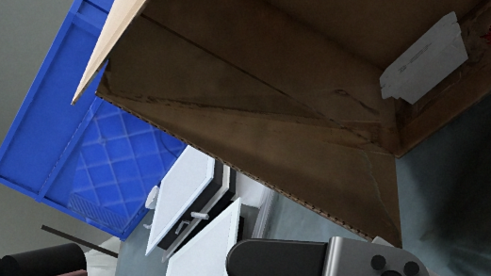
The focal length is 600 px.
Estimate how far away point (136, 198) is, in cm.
114.7
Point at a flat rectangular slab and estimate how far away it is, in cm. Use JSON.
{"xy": [187, 189], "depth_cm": 83.8}
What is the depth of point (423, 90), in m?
0.518
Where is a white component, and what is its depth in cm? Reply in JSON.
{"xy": [422, 62], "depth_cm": 50.4}
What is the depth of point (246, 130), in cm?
41.5
